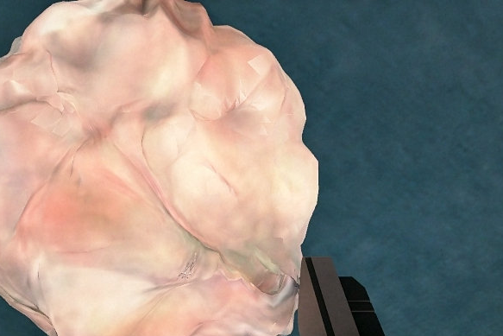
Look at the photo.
How big is the gap between the gripper tips and pixel (210,143)? 43 mm.
Determine the axial distance between the fingertips and pixel (120,206). 16 mm.
How do I reposition the tool tip sideways and up or down so it's aimed at pixel (120,206)? Left: 5 mm and up: 12 mm.
